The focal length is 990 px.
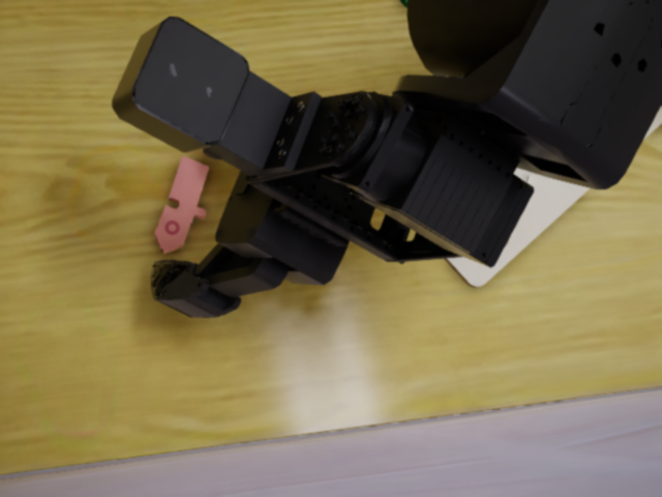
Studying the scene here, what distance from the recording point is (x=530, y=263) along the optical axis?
0.72 metres

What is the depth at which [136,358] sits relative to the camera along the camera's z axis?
0.66m

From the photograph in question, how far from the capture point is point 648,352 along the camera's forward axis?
0.72m

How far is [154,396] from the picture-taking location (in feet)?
2.17

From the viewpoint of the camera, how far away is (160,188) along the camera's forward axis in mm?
688

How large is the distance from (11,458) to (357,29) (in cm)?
38.7

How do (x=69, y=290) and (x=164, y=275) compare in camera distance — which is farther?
(x=69, y=290)

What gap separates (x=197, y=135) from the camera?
1.435 feet

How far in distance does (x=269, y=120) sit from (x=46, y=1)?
12.62 inches

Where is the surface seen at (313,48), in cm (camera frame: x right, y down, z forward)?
(-1.3, -14.8, 72.8)

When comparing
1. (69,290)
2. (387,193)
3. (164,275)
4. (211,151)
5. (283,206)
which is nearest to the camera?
(387,193)

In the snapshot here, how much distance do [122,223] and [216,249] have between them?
0.465 ft

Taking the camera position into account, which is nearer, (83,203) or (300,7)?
(83,203)

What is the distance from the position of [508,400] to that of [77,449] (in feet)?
0.98

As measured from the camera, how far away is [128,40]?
2.315ft

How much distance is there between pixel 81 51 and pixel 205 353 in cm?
23.1

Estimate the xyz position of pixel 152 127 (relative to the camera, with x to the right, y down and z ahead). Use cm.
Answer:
(-8.0, -5.4, 44.3)

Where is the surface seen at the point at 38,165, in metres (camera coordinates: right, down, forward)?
(-0.201, -0.057, 0.678)

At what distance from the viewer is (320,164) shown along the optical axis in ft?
1.40

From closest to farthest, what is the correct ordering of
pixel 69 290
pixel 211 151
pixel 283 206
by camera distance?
pixel 211 151
pixel 283 206
pixel 69 290

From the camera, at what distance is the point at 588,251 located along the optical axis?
28.81 inches

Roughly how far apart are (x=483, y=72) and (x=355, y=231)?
137 mm

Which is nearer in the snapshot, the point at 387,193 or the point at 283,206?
the point at 387,193
